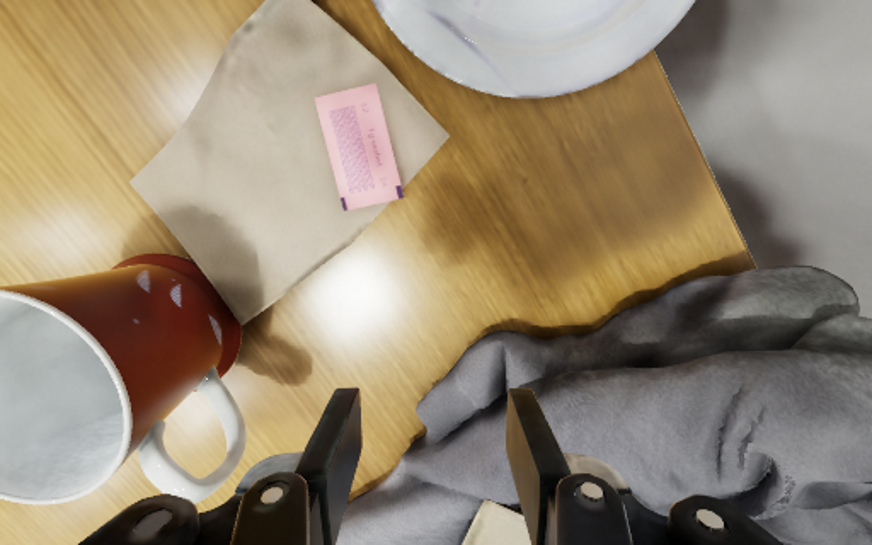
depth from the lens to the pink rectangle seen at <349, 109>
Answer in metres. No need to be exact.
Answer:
0.20 m.
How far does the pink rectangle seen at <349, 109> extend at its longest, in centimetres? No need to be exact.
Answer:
close to 6 cm
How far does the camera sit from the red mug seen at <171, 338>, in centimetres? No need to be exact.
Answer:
Depth: 18 cm.
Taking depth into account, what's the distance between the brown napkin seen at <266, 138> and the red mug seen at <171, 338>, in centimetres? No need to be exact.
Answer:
Close to 11 cm.
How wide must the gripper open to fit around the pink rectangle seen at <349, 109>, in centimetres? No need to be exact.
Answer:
I'd say 3 cm.
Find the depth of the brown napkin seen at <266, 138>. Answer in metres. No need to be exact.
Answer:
Estimated at 0.21 m.
